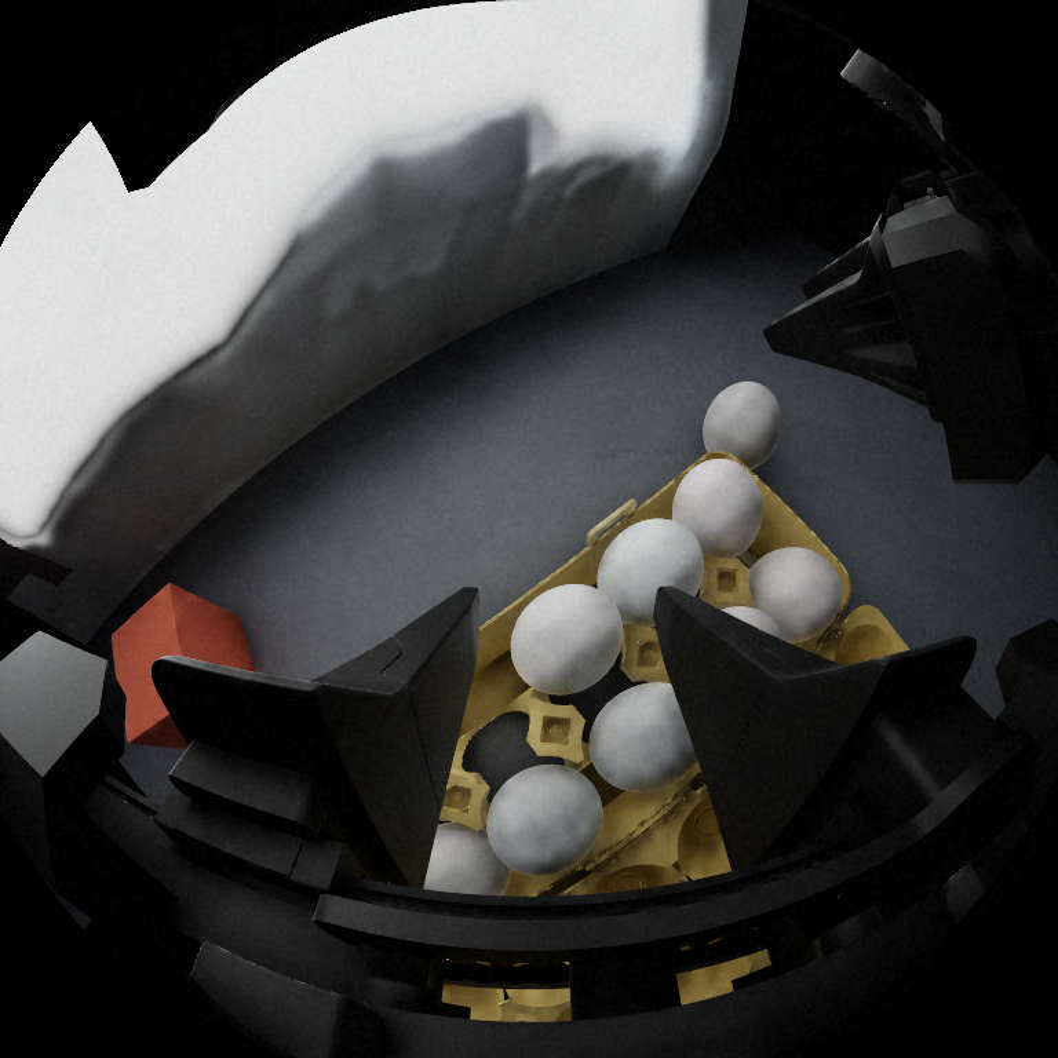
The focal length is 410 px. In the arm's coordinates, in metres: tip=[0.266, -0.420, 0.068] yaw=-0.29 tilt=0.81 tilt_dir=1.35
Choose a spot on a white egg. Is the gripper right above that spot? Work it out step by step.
White egg: pixel (730, 416)
Spot straight below the gripper: (568, 621)
Error right in the picture ≈ 0.081 m
Error up in the picture ≈ 0.094 m
Picture right, in the arm's axes = (cos(yaw), sin(yaw)) = (cos(-0.29), sin(-0.29)) = (0.958, -0.286)
Picture up, in the arm's axes = (-sin(yaw), cos(yaw)) = (0.286, 0.958)
Move = error right * picture right + error up * picture up = 0.081 * (0.958, -0.286) + 0.094 * (0.286, 0.958) = (0.104, 0.067) m
Target = tip + move = (0.266, -0.420) + (0.104, 0.067) = (0.370, -0.353) m
Distance to move = sqrt(0.104^2 + 0.067^2) = 0.124 m
Lined up (within 0.02 m)? 0.124 >= 0.02, so no
